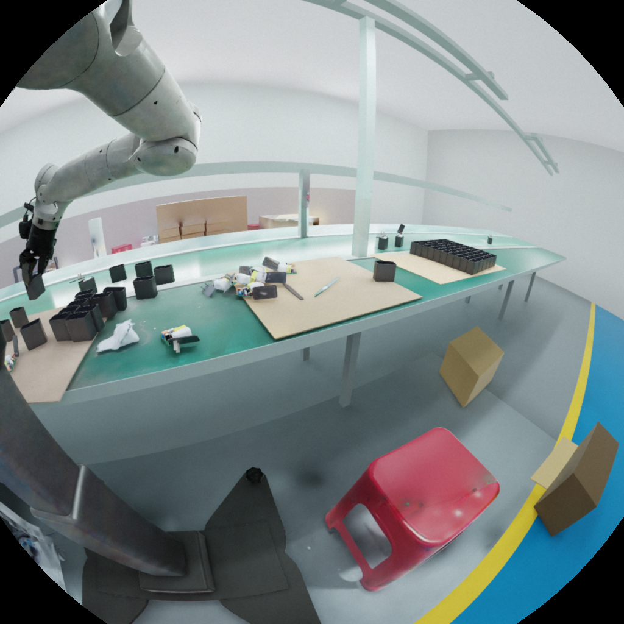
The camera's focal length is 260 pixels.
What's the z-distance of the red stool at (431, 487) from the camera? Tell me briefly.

Estimated at 42 cm.

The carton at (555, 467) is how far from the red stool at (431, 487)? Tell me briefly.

~60 cm

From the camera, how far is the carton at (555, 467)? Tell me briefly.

Approximately 48 cm.

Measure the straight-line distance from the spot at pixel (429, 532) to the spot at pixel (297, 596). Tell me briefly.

Somewhere around 48 cm.

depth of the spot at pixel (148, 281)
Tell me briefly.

Estimated at 53 cm.

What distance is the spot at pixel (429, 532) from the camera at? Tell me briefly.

33 cm or so.

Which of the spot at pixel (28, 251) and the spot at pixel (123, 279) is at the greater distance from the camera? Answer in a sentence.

The spot at pixel (123, 279) is more distant.

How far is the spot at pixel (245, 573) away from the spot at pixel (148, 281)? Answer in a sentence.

That's roughly 88 cm.

